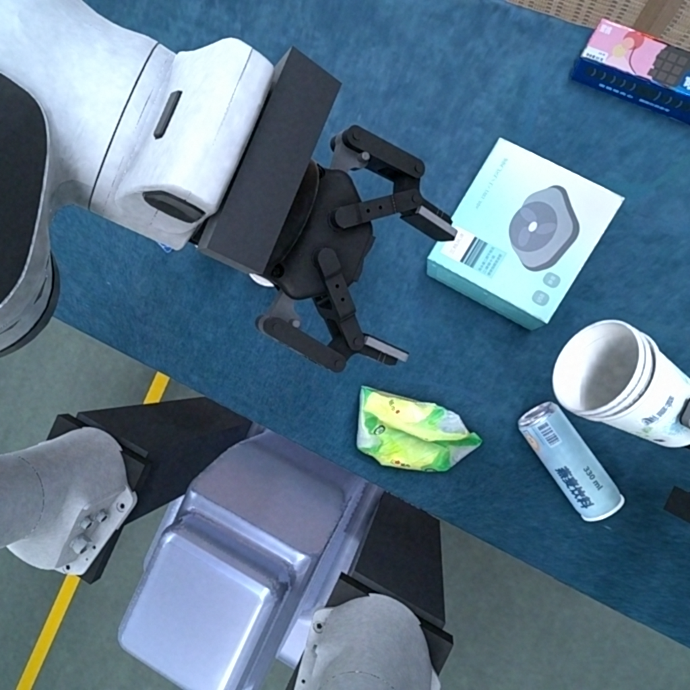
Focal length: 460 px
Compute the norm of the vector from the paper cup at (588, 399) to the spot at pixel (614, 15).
A string stretched from the paper cup at (588, 399) to the spot at pixel (614, 15) would measure 1066 mm.
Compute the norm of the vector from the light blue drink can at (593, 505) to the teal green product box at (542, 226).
A string stretched from the light blue drink can at (593, 505) to the teal green product box at (542, 226) would measure 336 mm.
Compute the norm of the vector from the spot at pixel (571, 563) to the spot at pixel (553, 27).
A string stretched from the spot at pixel (571, 563) to the spot at pixel (553, 27) would measure 725 mm.
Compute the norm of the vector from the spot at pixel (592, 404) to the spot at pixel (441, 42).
A string stretched from the spot at pixel (592, 404) to the spot at pixel (441, 42) would measure 575 mm.
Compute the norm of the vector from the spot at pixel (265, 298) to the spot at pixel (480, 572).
A string stretched from the spot at pixel (265, 298) to the spot at pixel (480, 572) would measure 1088 mm.
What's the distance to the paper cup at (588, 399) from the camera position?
The estimated depth of the paper cup at (588, 399) from the camera is 365 mm.
